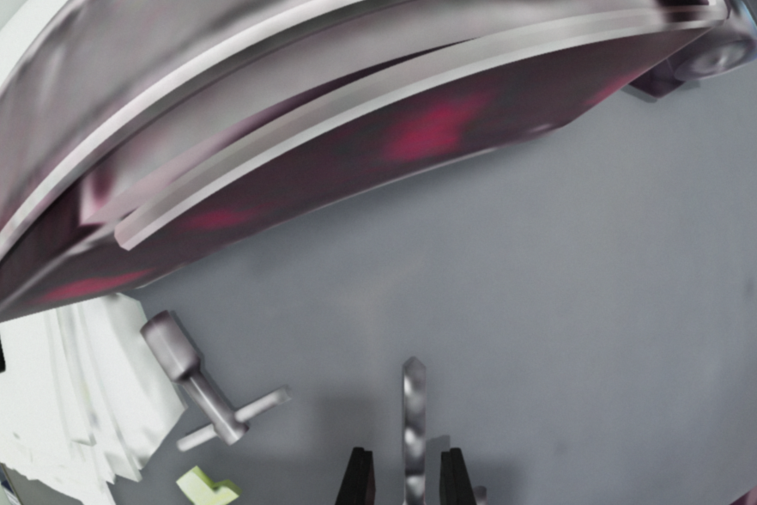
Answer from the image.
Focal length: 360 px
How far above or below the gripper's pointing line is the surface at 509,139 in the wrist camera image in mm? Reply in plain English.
In gripper coordinates, the vertical delta from the gripper's pointing axis to the surface at 509,139 is 120 mm up.

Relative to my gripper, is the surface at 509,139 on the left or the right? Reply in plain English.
With the gripper as reference, the surface at 509,139 sits to the right.

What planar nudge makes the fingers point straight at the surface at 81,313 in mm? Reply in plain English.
In the wrist camera view, aligning the jaws with the surface at 81,313 takes a move of 165 mm to the left and 54 mm up.

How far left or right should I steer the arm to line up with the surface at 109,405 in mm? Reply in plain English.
The horizontal offset in the image from the tool tip to the surface at 109,405 is 154 mm to the left.

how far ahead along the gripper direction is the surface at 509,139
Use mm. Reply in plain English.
The remaining forward travel before the fingers are even with the surface at 509,139 is 16 mm.

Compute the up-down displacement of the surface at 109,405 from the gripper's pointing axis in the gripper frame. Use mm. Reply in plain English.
From the hand camera's perspective, the surface at 109,405 is offset from the gripper centerline by 6 mm up.

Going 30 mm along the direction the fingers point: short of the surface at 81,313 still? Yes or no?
no

